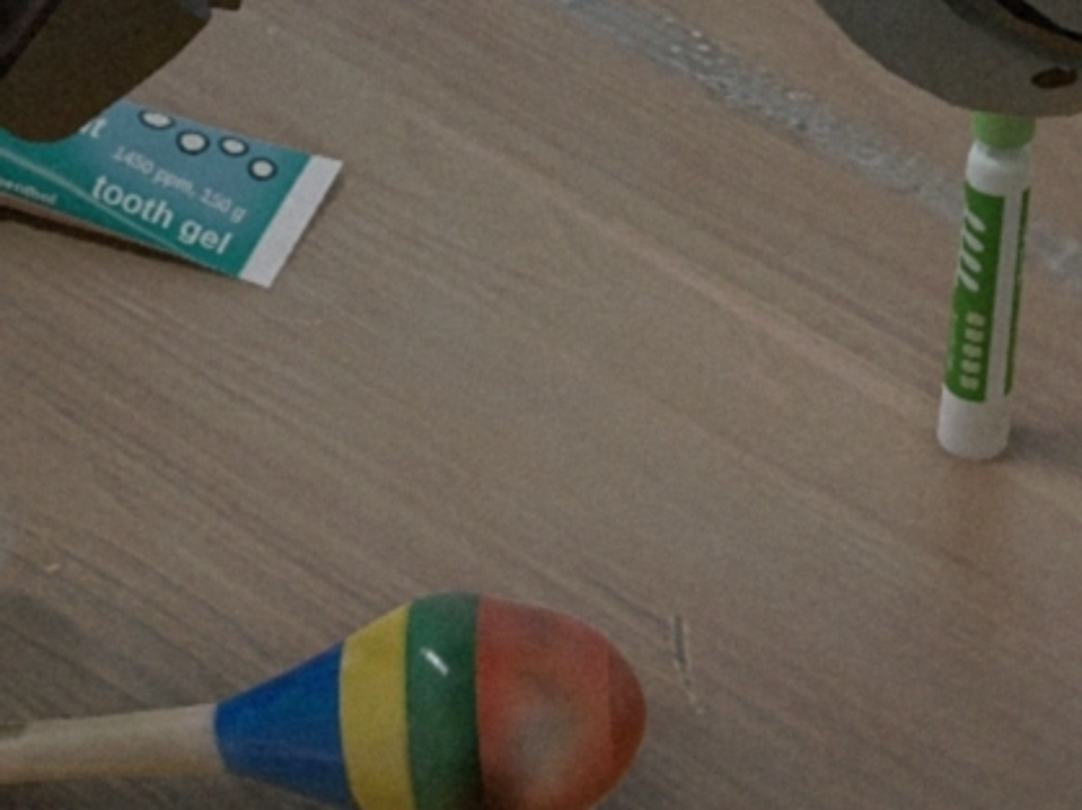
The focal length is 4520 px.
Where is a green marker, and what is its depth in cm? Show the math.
Pixel: (977, 350)
Endpoints: (953, 297), (1019, 304)
Apparent size = sqrt((1019 - 953)^2 + (304 - 297)^2) = 66 px
Physical size: about 1.7 cm
Depth = focal length * physical size / apparent size = 4520 * 1.7 / 66 = 116.4 cm
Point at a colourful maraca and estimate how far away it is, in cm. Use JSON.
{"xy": [467, 728], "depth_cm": 100.5}
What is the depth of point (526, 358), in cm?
119.3
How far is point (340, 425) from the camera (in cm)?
116.6
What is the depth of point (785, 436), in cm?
117.3
